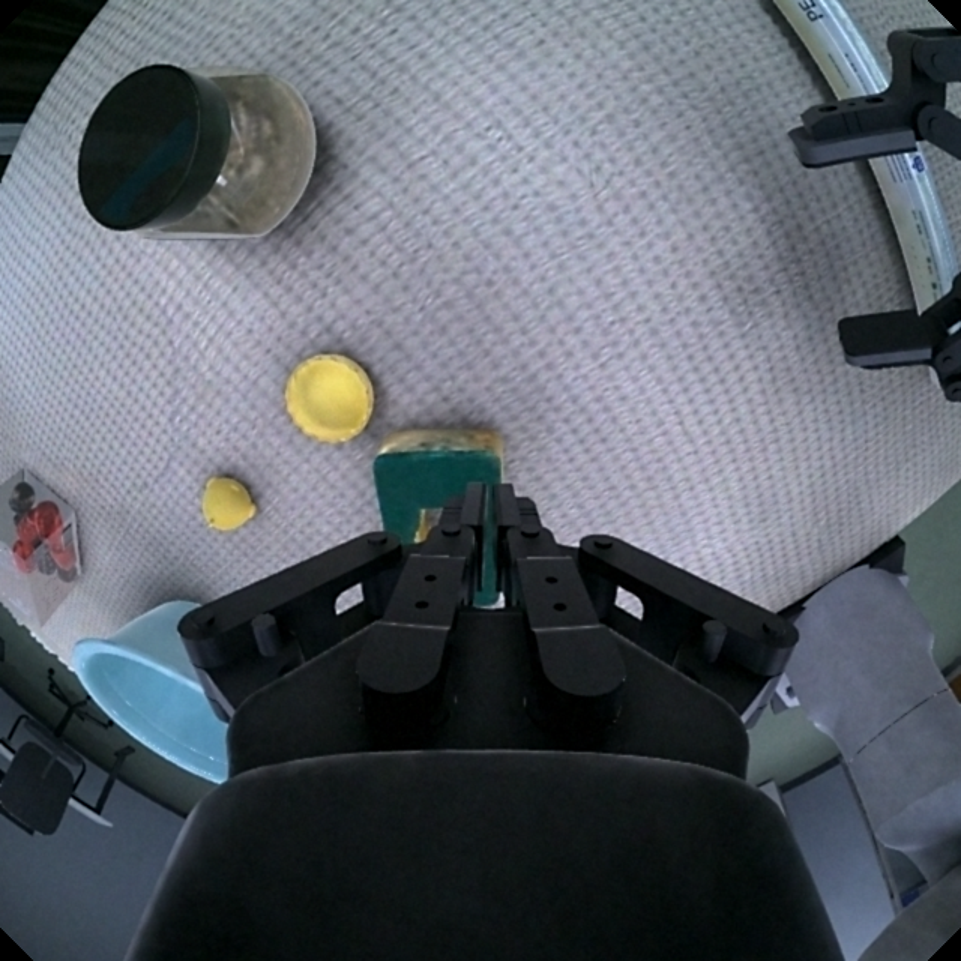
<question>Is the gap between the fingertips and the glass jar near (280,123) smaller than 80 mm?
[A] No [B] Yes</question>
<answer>A</answer>
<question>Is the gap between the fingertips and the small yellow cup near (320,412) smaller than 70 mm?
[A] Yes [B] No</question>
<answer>B</answer>
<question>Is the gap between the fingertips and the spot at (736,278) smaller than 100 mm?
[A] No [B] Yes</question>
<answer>A</answer>
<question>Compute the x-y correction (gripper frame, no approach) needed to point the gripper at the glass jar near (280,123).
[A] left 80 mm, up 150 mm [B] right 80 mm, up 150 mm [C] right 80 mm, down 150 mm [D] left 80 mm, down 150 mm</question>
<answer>A</answer>
